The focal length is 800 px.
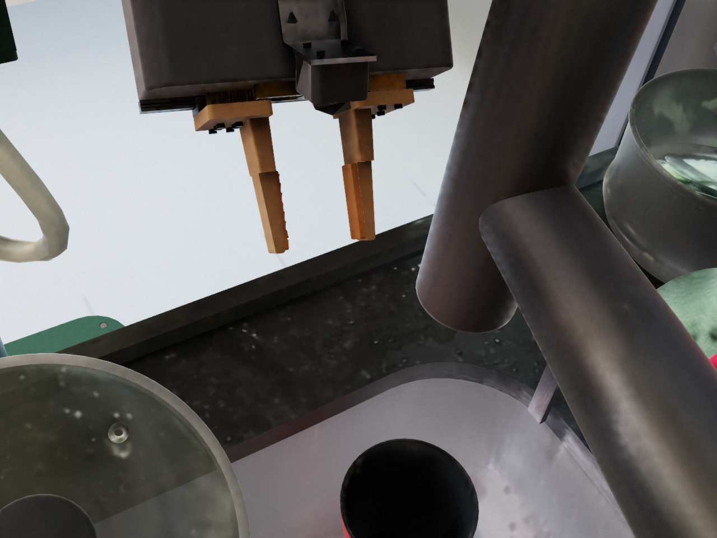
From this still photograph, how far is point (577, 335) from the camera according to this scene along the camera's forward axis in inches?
6.86

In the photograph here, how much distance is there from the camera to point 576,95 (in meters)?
0.174

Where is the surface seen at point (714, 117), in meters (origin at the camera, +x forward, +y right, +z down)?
(0.716, 0.319, -0.136)

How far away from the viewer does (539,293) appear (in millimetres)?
185

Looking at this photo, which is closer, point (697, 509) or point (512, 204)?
point (697, 509)

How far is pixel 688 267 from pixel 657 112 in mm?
165

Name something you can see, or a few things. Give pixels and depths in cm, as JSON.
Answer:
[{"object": "black faucet", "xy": [667, 457], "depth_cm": 15.3}]

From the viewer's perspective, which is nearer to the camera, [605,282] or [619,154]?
[605,282]

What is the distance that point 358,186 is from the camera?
364 millimetres

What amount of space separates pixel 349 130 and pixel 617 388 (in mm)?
227

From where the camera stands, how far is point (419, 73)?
36.9 cm

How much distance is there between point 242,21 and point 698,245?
0.408m

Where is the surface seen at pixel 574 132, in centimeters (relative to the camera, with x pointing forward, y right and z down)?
(18.3, 4.9, -3.1)

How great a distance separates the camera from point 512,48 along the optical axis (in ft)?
0.563

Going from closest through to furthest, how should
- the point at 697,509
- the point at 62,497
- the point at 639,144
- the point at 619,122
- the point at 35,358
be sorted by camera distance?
the point at 697,509 < the point at 62,497 < the point at 35,358 < the point at 639,144 < the point at 619,122

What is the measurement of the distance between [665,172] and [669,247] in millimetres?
63

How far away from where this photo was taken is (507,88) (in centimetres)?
17.8

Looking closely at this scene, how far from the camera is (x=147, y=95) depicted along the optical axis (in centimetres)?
33.3
